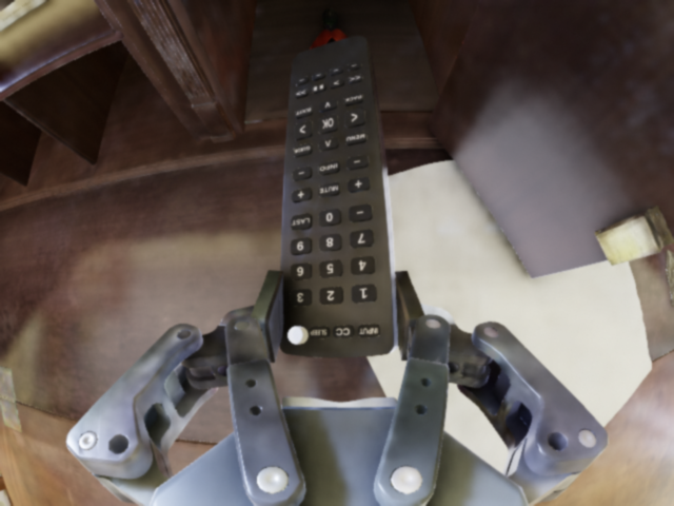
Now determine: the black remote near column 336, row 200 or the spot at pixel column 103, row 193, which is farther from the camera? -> The spot at pixel column 103, row 193
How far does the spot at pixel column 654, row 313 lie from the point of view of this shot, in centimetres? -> 22 centimeters
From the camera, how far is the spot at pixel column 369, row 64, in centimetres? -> 15 centimeters
